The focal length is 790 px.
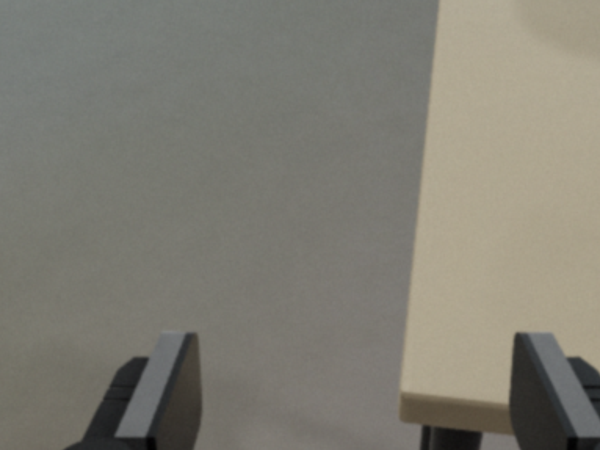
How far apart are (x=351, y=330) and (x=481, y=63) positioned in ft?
2.99

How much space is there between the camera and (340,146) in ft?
5.40

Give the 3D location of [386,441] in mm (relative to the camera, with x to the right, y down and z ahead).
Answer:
(126, 313, 1162)

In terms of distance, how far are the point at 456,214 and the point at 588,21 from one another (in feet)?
0.63

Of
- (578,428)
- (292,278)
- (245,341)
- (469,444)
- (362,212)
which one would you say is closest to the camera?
(578,428)

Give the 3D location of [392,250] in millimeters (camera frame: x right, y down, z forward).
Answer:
(169, 45, 1428)

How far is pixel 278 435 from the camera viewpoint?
1181 millimetres

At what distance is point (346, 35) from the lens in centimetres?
195.9

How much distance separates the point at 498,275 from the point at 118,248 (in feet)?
4.00

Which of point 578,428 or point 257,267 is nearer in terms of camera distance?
point 578,428

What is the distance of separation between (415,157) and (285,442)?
681 mm

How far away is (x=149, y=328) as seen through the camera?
1.33 m

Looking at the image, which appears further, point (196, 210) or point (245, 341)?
point (196, 210)

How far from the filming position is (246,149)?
1.65 metres

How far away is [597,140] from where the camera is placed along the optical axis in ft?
1.25

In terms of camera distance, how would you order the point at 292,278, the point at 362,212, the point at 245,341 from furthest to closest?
the point at 362,212, the point at 292,278, the point at 245,341

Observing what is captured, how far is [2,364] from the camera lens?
1.30 meters

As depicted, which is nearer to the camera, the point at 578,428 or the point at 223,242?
the point at 578,428

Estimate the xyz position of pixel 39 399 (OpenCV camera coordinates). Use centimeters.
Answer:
(-39.8, 26.5, 125.0)

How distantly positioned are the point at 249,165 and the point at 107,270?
365mm

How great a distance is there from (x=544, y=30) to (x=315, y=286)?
956 millimetres

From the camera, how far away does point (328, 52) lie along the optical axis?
190.6cm

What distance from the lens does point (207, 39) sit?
1973 mm
